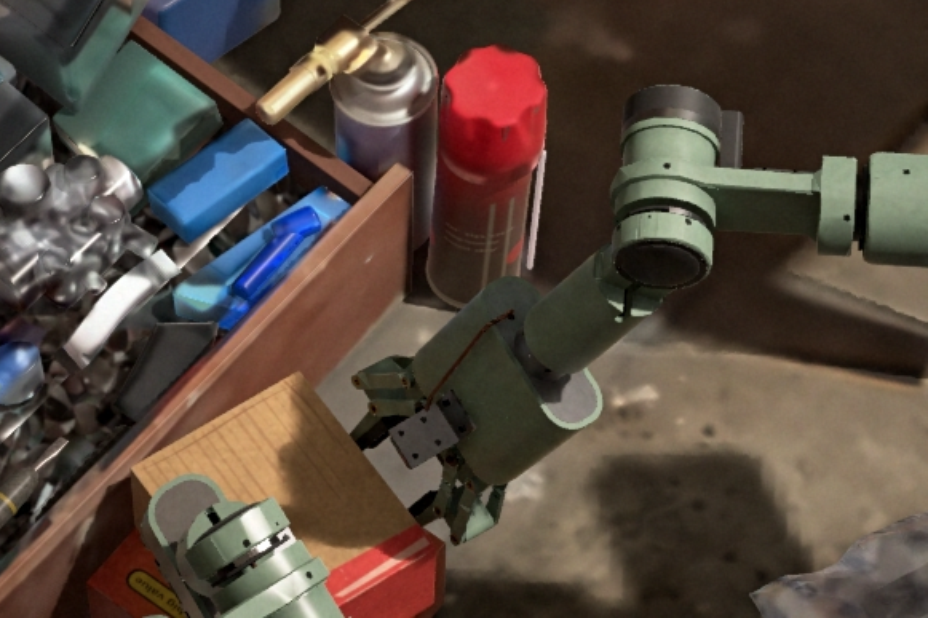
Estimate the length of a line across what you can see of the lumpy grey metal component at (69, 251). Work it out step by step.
Actual size ≈ 9.2 cm
Edge pixels: (55, 163), (77, 301)
Size in the image = √((77 - 55)² + (301 - 163)²) = 140 px
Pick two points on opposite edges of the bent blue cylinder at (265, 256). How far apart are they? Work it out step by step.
Actual size ≈ 7.7 cm
Edge pixels: (232, 290), (314, 208)
Size in the image = √((314 - 232)² + (290 - 208)²) = 116 px
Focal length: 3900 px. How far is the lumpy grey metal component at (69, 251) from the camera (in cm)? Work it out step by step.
Depth = focal length × actual size / size in the image = 3900 × 9.2 / 140 = 256.3 cm
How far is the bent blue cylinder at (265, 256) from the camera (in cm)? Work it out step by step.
Depth = focal length × actual size / size in the image = 3900 × 7.7 / 116 = 258.9 cm
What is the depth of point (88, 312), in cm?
251.7
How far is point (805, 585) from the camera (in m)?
2.518
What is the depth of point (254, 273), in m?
2.507
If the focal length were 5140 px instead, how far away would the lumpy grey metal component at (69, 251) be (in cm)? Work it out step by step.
Depth = focal length × actual size / size in the image = 5140 × 9.2 / 140 = 337.8 cm
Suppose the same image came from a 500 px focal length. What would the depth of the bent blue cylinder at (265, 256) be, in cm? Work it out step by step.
Depth = focal length × actual size / size in the image = 500 × 7.7 / 116 = 33.2 cm
